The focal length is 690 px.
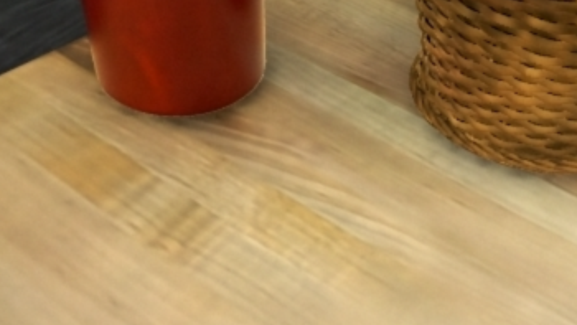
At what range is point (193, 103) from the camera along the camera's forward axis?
314 mm

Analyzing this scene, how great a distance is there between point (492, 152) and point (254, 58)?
0.380 ft

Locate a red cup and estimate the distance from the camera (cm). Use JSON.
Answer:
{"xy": [208, 25], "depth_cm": 29.1}

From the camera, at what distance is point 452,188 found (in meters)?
0.289

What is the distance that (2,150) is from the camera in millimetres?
306

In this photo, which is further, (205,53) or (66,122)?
(66,122)

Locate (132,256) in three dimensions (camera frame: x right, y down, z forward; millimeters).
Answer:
(-56, 34, 264)

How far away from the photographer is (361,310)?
0.801 ft

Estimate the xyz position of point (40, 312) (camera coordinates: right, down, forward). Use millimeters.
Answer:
(-82, 50, 246)

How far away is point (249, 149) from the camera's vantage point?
1.008 ft

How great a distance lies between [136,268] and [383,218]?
9.5cm

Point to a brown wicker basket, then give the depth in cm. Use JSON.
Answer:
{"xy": [480, 7], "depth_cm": 24.3}

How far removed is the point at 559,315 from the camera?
0.241m

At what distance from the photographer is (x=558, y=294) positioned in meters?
0.248

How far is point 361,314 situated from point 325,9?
0.208 meters

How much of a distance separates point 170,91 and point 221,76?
0.89 inches

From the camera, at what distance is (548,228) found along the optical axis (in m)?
0.272
